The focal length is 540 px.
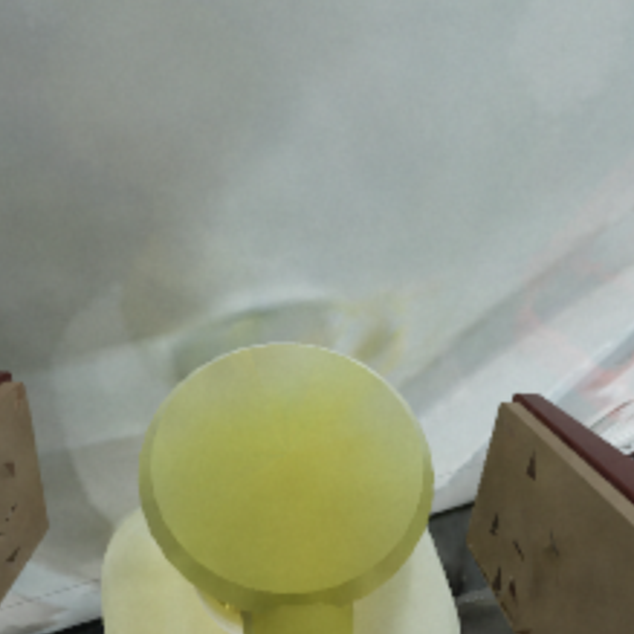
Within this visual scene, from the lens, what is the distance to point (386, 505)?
58mm

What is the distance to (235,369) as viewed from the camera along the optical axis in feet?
0.223

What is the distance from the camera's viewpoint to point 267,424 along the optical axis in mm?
63

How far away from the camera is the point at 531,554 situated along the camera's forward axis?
56 millimetres

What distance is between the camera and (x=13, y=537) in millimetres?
58

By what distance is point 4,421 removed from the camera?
0.059 meters
